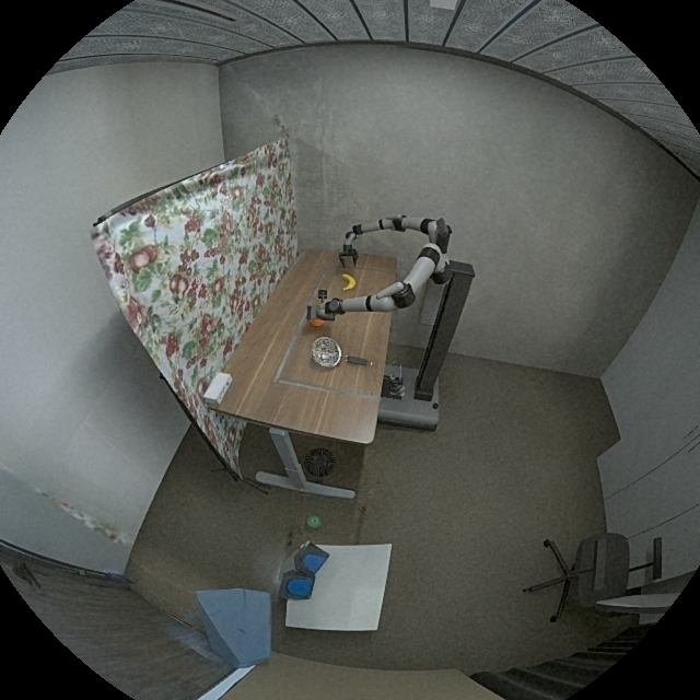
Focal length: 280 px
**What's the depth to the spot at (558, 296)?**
1.90 m

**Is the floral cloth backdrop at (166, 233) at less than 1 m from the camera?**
Yes

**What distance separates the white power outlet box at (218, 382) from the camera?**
1.14 m

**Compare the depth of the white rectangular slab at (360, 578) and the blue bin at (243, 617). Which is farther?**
The white rectangular slab

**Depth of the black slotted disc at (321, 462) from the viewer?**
1.74 m

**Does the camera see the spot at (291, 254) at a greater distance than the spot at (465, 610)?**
Yes

